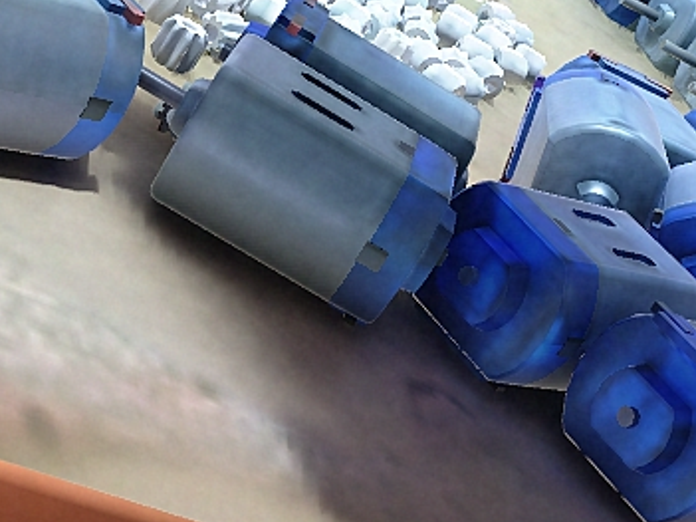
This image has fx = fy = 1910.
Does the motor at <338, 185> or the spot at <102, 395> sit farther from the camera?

the motor at <338, 185>

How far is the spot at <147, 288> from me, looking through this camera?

0.160 m

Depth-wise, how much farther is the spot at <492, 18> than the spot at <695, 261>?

0.091 m

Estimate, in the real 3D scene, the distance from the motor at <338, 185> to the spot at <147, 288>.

0.021 m

